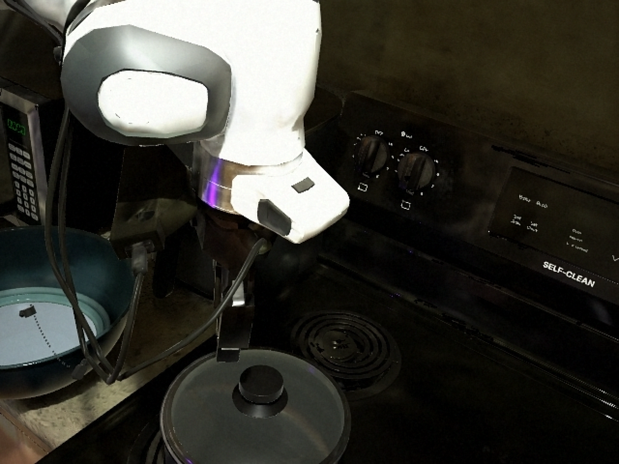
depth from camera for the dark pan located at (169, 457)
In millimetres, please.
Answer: 632 millimeters
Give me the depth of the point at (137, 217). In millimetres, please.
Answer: 485 millimeters
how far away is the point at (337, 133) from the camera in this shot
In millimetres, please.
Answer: 968 millimeters
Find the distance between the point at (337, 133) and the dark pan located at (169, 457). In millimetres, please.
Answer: 526 millimeters
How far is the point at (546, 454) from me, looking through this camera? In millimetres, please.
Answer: 791 millimeters
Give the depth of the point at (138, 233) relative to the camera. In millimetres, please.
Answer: 471 millimeters
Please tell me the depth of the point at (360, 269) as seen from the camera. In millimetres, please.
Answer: 1043 millimeters
